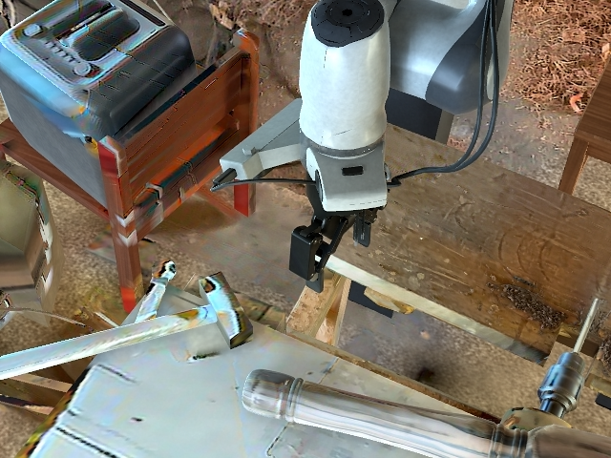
closer to camera: the red brown wooden chair seen at (194,135) or the turned wooden leg seen at (448,428)?

The turned wooden leg.

Give me the depth of the steel wrench seen at (162,272). Round it.

1.5 m.

I'd like the distance from the camera to the long metal bar seen at (60,352). Round it.

1.4 m.

Along the viewing direction, how far away is the point at (515,298)? Round it.

1.5 m.

Which one's further back, the point at (200,145) or the point at (414,4)?

The point at (200,145).

